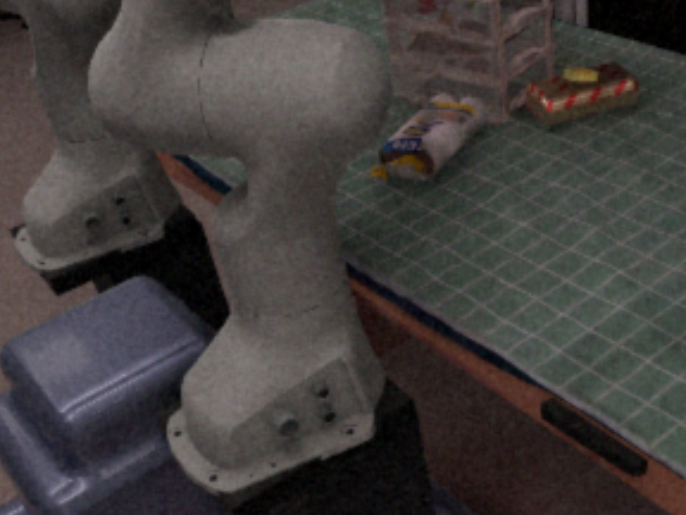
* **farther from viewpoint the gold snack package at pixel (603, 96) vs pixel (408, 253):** gold snack package at pixel (603, 96)
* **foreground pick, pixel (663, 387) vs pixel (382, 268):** pixel (663, 387)
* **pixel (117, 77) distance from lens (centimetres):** 77.1
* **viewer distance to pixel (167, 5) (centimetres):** 71.9
